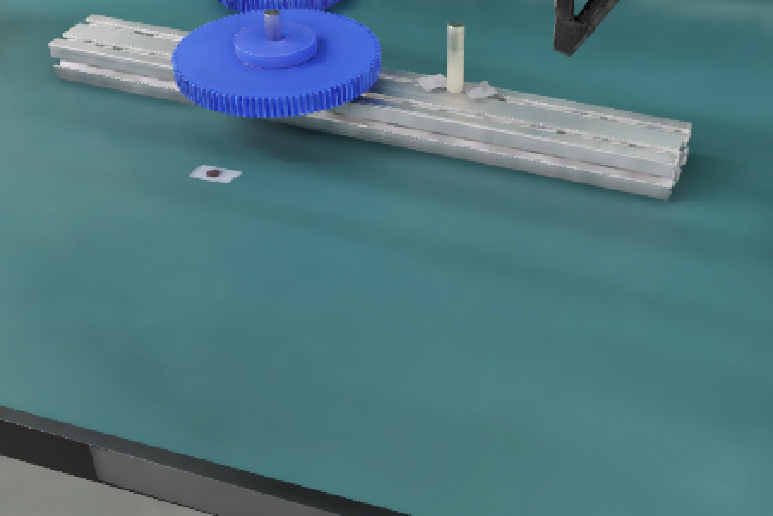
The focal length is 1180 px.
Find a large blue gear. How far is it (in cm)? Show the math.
Location: (245, 69)
Edges: (171, 63), (380, 63)
Size in pixels = 380 - 171 = 209 px
Physical size: about 15.1 cm
Depth = focal length * physical size / size in pixels = 1180 * 15.1 / 209 = 85.3 cm
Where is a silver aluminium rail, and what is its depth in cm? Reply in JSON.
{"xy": [576, 136], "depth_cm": 83.5}
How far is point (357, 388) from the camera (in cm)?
66.4
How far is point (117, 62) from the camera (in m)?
0.915
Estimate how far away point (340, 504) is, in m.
0.599
